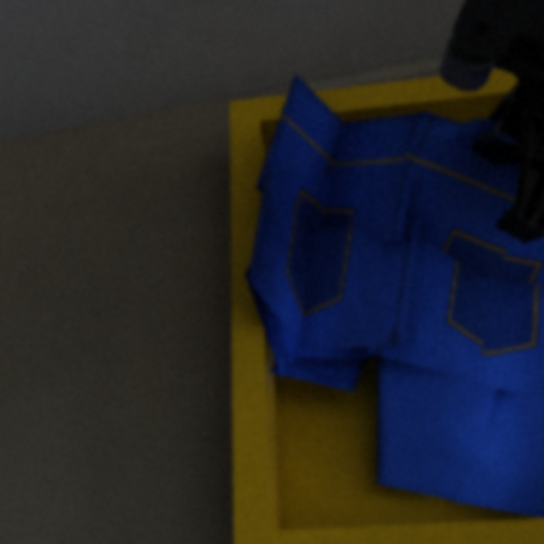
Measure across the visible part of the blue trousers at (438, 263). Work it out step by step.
Physical size ≈ 23.6 cm
Opposite edges: (391, 486), (469, 121)
Apparent size = √((469 - 391)² + (486 - 121)²) = 373 px
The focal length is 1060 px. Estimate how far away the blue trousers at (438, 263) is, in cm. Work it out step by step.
Depth = focal length · physical size / apparent size = 1060 · 23.6 / 373 = 67.1 cm
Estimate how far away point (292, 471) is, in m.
0.739
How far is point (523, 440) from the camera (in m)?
0.695
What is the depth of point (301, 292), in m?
0.733
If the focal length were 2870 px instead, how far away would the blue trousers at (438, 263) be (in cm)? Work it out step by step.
Depth = focal length · physical size / apparent size = 2870 · 23.6 / 373 = 181.6 cm
